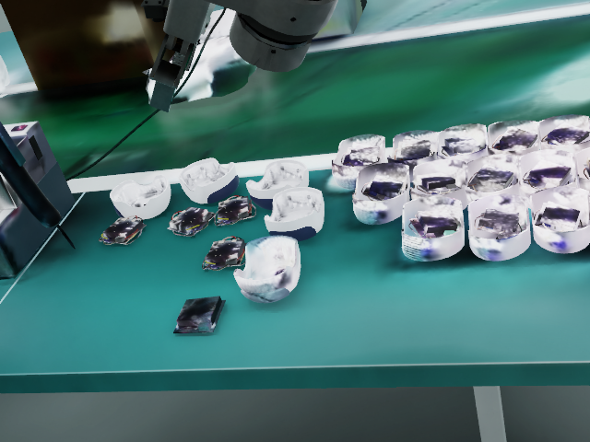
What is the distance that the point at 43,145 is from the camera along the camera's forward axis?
3.947 ft

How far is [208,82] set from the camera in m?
1.489

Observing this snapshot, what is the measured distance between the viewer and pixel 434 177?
3.408 feet

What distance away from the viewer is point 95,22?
1.662 m

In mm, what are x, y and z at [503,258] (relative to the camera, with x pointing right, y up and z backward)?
(238, -43, -926)

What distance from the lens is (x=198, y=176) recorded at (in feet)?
4.091

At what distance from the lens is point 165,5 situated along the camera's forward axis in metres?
0.916

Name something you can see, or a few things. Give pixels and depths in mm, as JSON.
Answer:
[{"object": "white shell", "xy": [508, 239], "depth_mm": 903}, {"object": "dark wired component", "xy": [118, 230], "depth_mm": 1162}, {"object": "black electric screwdriver", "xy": [13, 165], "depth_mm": 1086}]

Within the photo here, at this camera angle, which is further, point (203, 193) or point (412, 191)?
point (203, 193)

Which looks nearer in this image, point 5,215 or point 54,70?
point 5,215

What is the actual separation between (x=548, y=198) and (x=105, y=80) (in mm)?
1082

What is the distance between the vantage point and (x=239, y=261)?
1041mm

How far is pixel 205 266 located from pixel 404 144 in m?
0.323

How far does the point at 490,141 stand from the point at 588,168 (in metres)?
0.169

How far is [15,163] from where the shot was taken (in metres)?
1.089

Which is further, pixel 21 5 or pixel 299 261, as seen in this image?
pixel 21 5

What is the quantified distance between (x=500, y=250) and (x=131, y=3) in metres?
1.014

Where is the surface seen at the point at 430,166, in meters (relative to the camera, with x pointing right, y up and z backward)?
(0.179, 0.073, -1.077)
